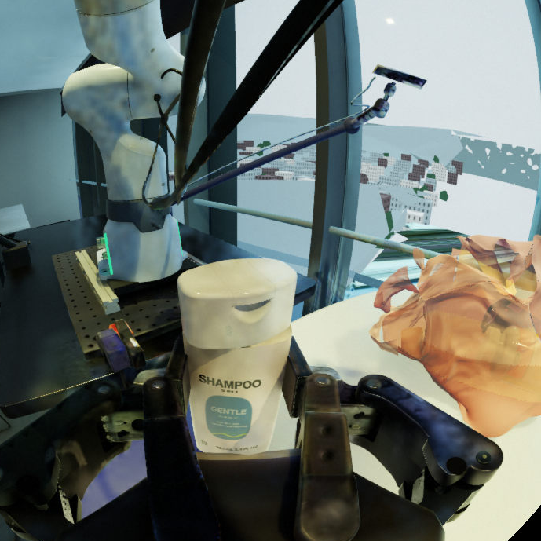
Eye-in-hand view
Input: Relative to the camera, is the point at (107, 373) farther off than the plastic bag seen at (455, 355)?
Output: Yes.
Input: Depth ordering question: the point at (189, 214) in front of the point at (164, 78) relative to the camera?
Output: No.
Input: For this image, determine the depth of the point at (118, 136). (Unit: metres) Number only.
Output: 0.36
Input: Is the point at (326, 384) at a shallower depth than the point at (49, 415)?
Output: No.
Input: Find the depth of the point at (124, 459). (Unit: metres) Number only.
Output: 0.15
